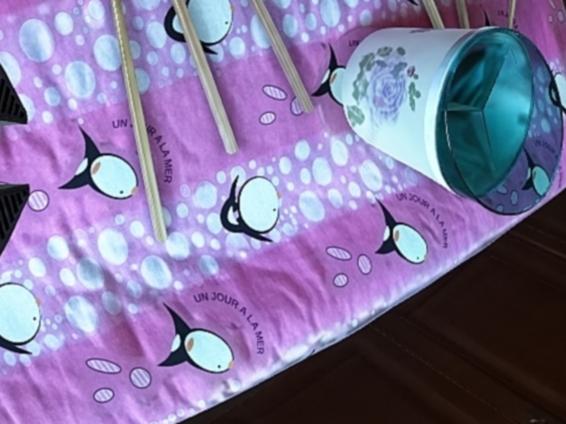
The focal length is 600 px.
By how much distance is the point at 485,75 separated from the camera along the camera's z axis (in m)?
0.415

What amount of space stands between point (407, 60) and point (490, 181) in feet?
0.385

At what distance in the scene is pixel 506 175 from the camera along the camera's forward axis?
447 millimetres

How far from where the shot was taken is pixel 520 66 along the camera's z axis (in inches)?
16.76

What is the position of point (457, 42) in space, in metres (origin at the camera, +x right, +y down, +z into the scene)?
(0.118, -0.110, 0.374)

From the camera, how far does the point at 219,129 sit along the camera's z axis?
0.406m

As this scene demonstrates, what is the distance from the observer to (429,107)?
1.224ft

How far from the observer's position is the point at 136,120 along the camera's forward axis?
0.363 metres

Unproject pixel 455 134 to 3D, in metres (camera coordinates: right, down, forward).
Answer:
(0.136, -0.059, 0.451)

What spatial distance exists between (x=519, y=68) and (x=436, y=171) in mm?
118

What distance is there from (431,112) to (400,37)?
0.080m

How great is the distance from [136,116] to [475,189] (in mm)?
252

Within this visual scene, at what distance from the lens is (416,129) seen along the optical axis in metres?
0.391

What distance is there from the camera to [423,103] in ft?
1.242
